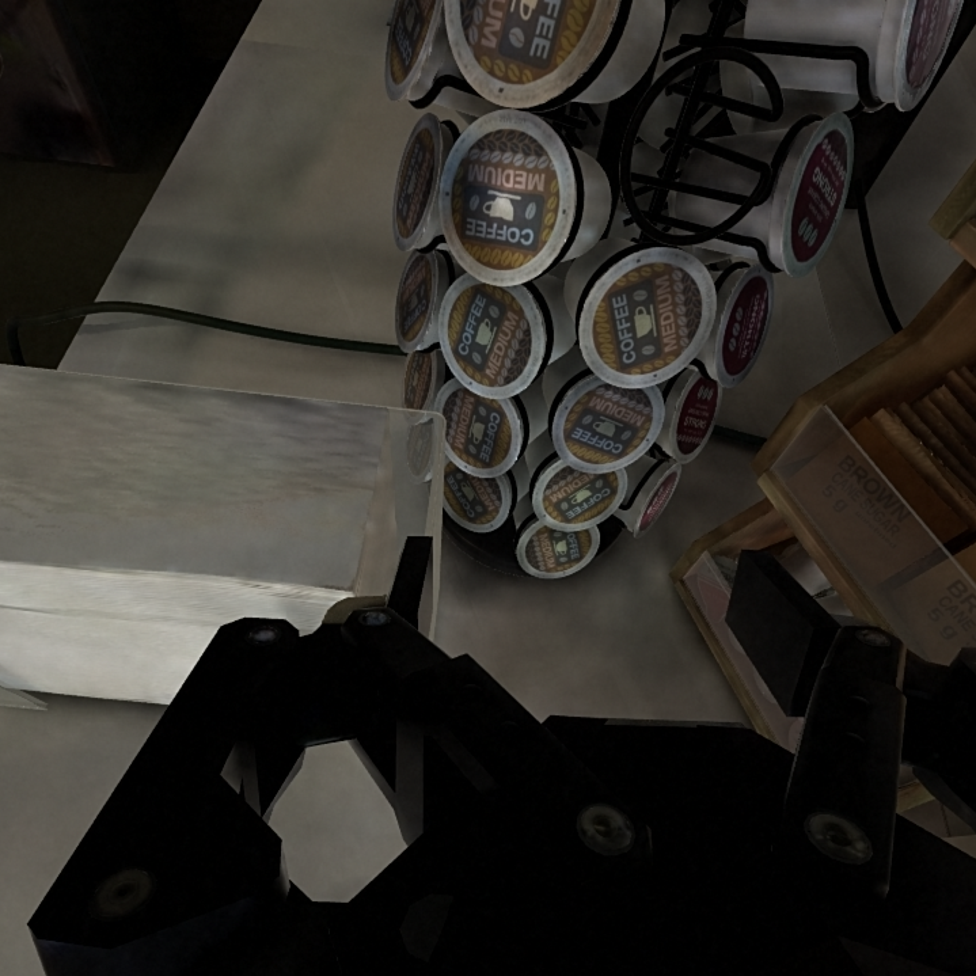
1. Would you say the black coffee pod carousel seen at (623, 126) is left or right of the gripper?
Right, that's it.
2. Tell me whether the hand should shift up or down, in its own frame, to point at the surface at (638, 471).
Move down.
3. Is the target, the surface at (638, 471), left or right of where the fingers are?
I'm going with right.
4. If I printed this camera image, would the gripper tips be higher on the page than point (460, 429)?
No.
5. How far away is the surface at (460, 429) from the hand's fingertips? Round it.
Around 16 cm to the surface at (460, 429).
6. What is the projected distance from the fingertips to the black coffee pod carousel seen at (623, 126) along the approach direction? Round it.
It's 12 cm.
